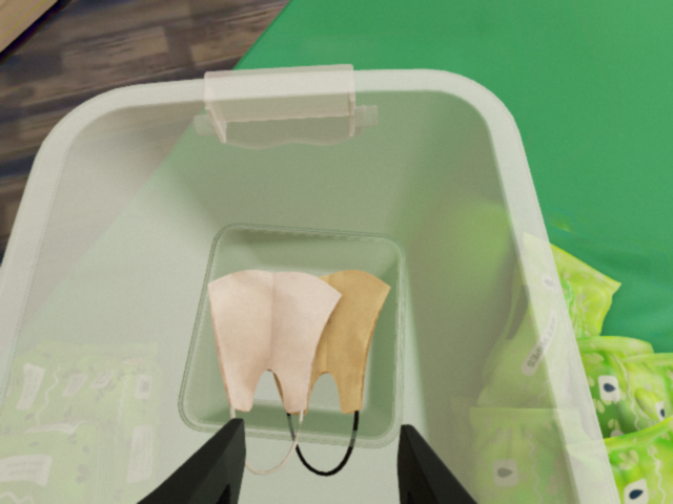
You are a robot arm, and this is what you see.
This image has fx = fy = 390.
At what distance from the camera does the small wipes pack @ [654, 400] appear? Use mm. Answer in JSON.
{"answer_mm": 277}
How far apart, point to point, are the small wipes pack @ [654, 400] and the surface at [42, 63]? Use mm. Answer in JSON.
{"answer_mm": 1931}
Tell me which of the surface at [42, 63] and the surface at [592, 211] is more distant from the lens. Answer in JSON.
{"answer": "surface at [42, 63]"}
Depth reading at the pale beige mask @ [284, 345]? Use mm. Answer in JSON.
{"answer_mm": 304}
How far do you reckon the yellow mask @ [348, 357] is from the pale beige mask @ [284, 345]? Use mm. Answer in JSON.
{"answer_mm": 51}
What is the true 3D distance from the surface at [158, 41] to the surface at [380, 38]? Use mm. Answer in JSON.
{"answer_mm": 1360}
